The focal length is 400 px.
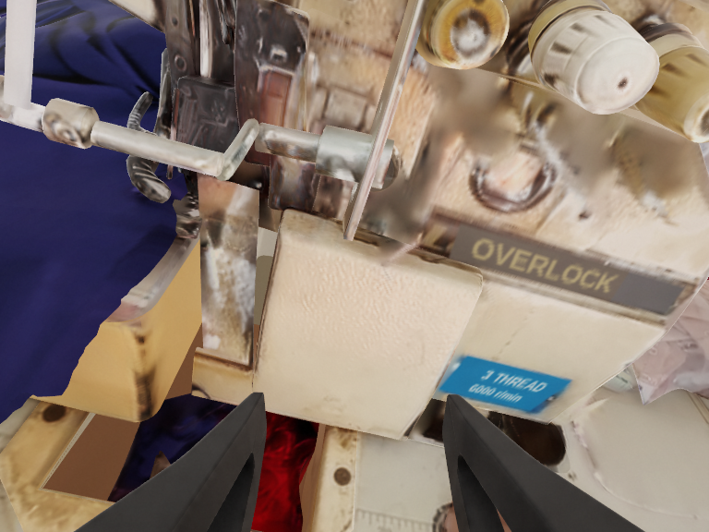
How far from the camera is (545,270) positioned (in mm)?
162

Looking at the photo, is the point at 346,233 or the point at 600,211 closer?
the point at 346,233

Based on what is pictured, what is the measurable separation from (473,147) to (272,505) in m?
0.176

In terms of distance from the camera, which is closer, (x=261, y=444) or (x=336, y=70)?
(x=261, y=444)

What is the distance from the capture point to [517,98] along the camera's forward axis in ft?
0.422

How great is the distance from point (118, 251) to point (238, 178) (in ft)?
0.191

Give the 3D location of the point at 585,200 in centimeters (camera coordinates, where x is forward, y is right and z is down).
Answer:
(14.5, 8.4, -2.4)

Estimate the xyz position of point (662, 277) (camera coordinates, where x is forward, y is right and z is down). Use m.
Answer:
(0.159, 0.122, 0.005)

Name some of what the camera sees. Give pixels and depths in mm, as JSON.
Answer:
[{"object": "beige machine cover", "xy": [381, 294], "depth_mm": 152}]

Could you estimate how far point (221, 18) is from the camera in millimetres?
130

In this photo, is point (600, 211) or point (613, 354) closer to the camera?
point (600, 211)

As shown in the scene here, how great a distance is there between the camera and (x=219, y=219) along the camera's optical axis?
15.9cm

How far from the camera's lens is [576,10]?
0.095 metres

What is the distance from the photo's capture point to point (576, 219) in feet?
0.491

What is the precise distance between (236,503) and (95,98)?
0.604 feet

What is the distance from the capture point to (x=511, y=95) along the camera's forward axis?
12.8 centimetres

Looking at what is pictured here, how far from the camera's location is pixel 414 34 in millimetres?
84
